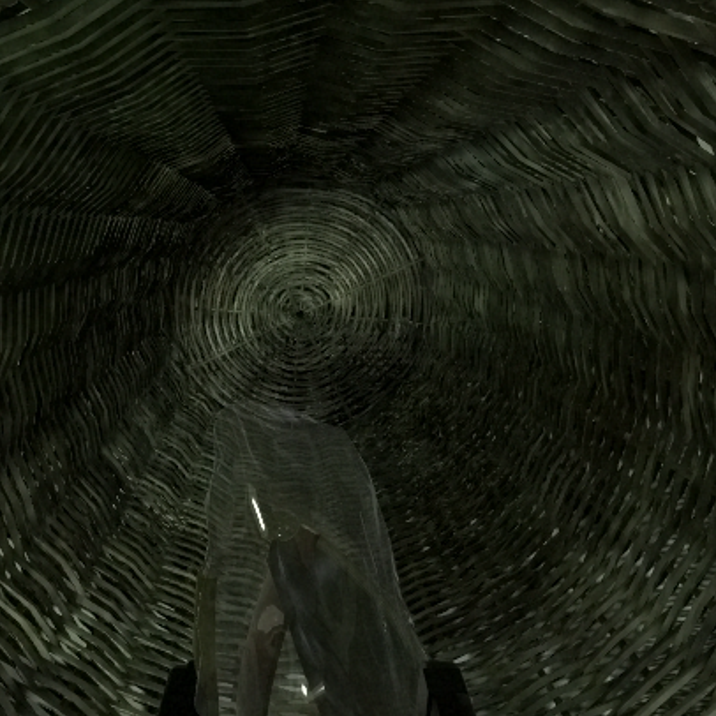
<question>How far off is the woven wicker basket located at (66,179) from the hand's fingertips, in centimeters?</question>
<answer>14.3</answer>
